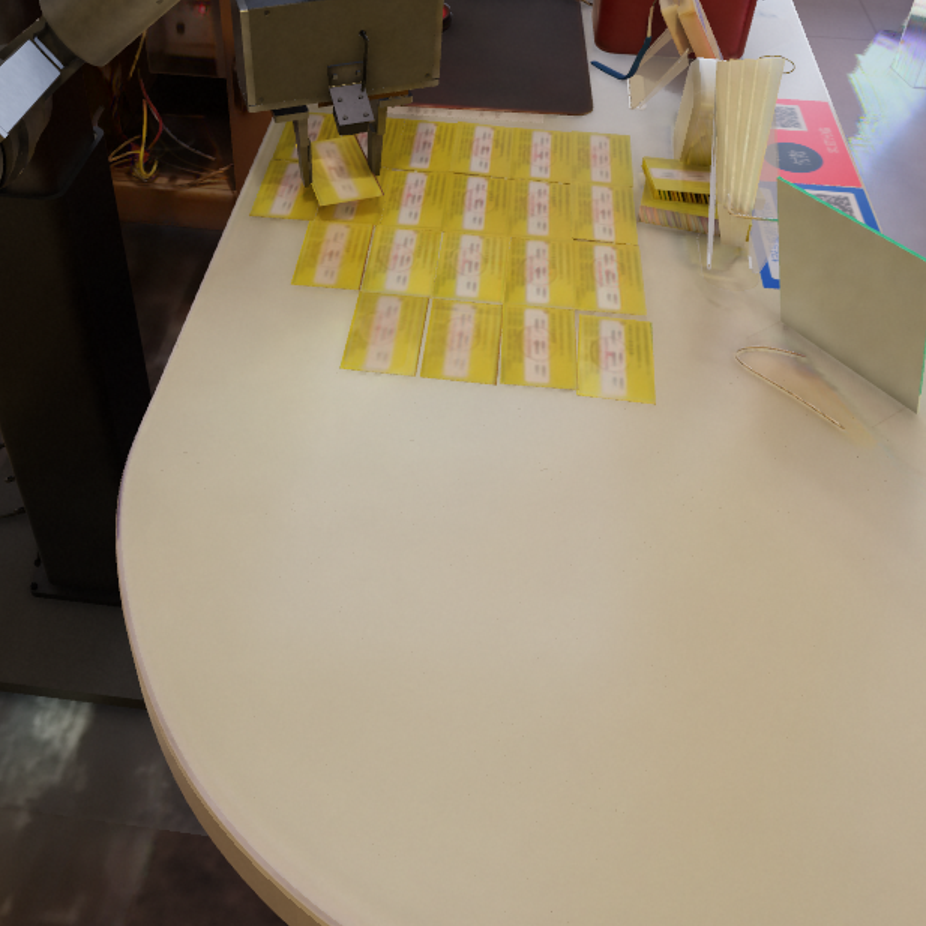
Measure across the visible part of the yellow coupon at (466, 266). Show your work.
Real size ≈ 5.4 cm
Edge pixels: (438, 264), (507, 271)
Size in pixels = sqrt((507 - 438)^2 + (271 - 264)^2) = 69 px
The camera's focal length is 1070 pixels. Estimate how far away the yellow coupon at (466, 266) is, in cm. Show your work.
Depth = focal length * real size / size in pixels = 1070 * 5.4 / 69 = 83.7 cm
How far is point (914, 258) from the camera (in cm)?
61.4
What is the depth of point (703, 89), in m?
0.893
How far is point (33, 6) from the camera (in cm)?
105.5
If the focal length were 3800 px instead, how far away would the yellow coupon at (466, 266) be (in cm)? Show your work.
Depth = focal length * real size / size in pixels = 3800 * 5.4 / 69 = 297.4 cm
